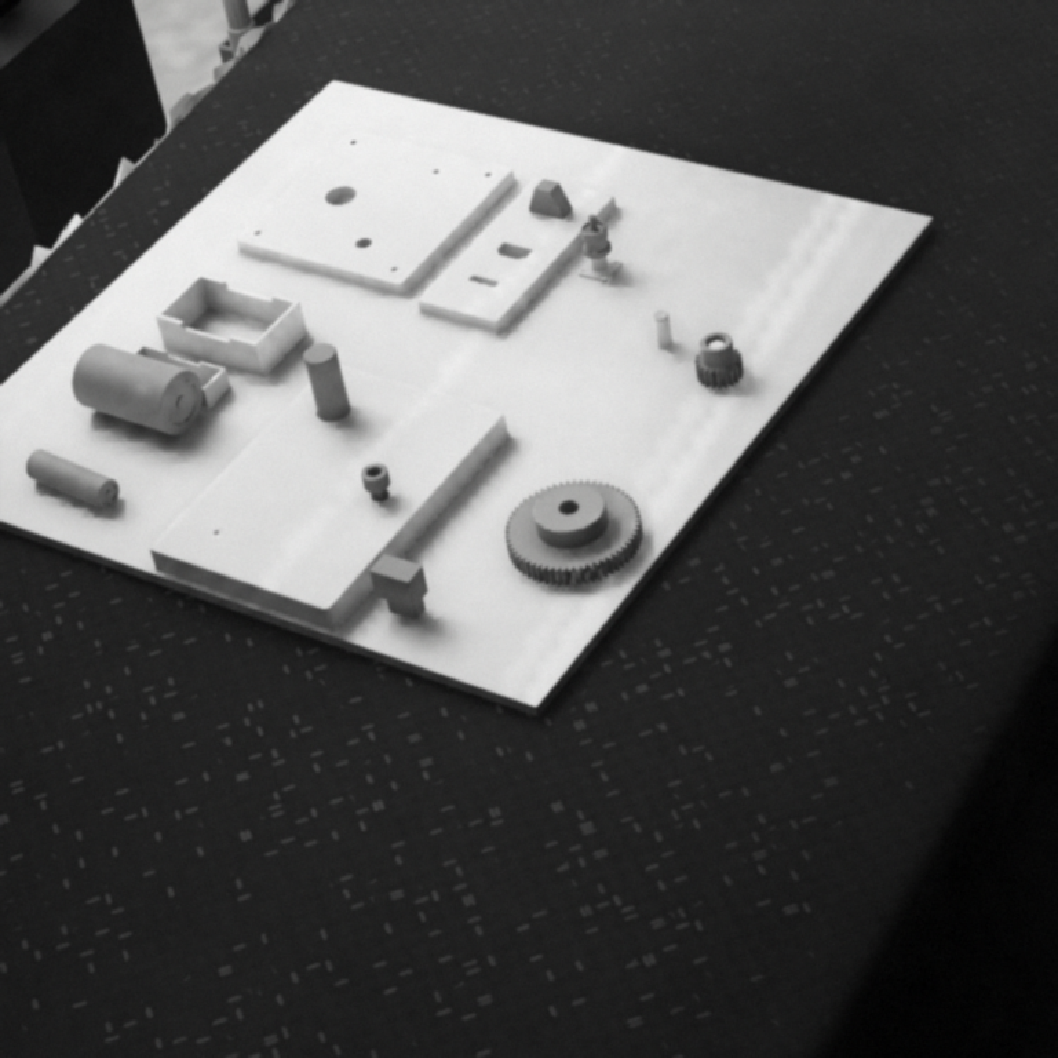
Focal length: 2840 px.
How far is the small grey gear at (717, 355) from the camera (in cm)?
136.9
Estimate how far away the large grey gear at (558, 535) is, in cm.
129.5
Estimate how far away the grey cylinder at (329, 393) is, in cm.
143.8
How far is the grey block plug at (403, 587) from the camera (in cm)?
129.5
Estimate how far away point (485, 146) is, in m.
1.565
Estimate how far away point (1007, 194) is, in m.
1.470
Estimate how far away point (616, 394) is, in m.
1.385
